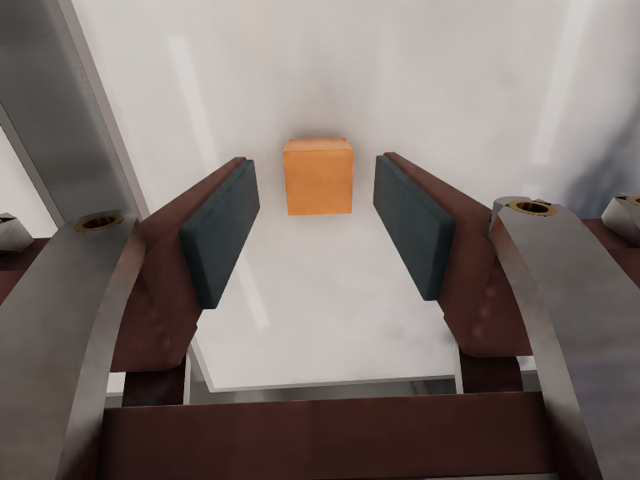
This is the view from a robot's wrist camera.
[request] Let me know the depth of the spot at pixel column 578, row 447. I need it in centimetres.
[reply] It's about 1.5 cm away.
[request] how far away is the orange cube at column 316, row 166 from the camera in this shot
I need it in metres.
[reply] I'd estimate 0.110 m.
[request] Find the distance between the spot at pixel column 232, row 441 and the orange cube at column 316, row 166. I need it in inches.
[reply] Best guess: 4.0 in.
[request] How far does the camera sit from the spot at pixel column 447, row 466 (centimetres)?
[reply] Maybe 1.8 cm.
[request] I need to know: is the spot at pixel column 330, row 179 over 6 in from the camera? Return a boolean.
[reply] False
